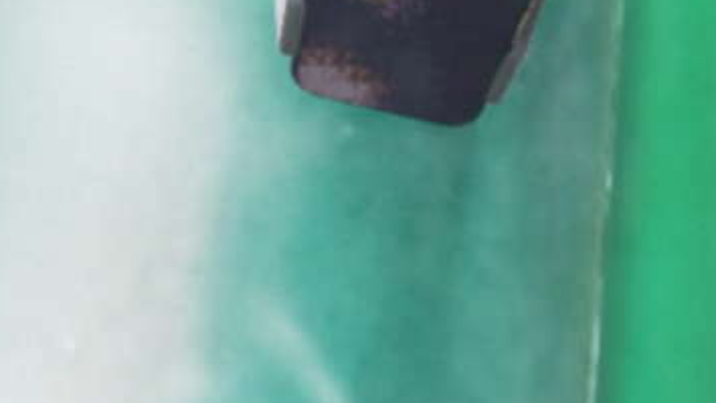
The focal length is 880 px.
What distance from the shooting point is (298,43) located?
0.15 metres

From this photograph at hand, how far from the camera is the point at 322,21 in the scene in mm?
142

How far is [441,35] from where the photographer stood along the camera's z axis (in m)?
0.14

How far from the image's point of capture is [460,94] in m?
0.15

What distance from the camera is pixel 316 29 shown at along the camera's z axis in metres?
0.14

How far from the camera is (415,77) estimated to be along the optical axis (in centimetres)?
15.0

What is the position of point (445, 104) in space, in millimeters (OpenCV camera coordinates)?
(15, -17, 154)

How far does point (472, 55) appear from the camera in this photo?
14.4 cm

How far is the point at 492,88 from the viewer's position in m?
0.15

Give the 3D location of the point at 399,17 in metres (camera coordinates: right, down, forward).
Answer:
(0.007, -0.029, 0.139)

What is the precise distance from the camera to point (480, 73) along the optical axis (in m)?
0.15
